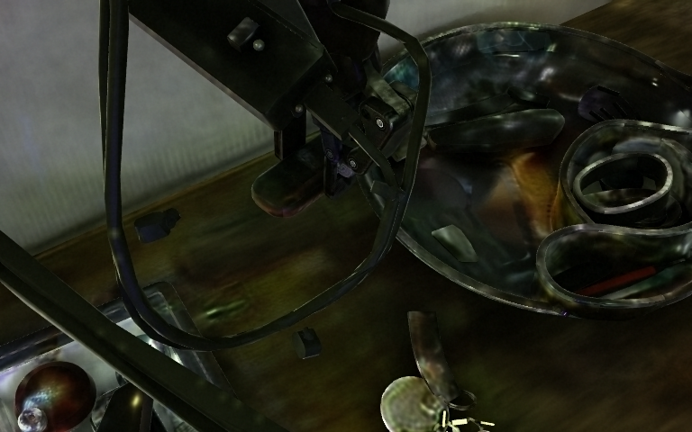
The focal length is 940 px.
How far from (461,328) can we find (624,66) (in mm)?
269

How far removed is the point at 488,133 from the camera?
0.69 meters

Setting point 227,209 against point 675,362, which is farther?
point 227,209

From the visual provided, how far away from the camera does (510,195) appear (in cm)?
67.4

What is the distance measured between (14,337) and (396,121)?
11.46 inches

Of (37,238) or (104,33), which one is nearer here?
(104,33)

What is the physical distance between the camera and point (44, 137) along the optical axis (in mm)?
586

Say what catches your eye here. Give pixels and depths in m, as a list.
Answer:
- reddish-brown sphere (50,406): 0.526 m
- small pale grey slab (458,246): 0.628 m
- pale oval ring (608,216): 0.624 m

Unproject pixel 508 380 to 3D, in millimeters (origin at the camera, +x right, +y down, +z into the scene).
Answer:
(100, 101, 577)

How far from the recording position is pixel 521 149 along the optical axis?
706 mm

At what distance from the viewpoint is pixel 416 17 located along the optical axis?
0.71 m

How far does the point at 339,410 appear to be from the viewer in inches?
22.11

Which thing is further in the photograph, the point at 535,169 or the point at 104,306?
the point at 535,169

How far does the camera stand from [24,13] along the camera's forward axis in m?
0.53

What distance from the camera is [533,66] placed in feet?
2.45

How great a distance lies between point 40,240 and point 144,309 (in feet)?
1.05

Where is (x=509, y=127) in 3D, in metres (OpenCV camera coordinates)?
(0.121, -0.066, 0.700)

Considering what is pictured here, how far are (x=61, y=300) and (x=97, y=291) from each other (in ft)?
1.49
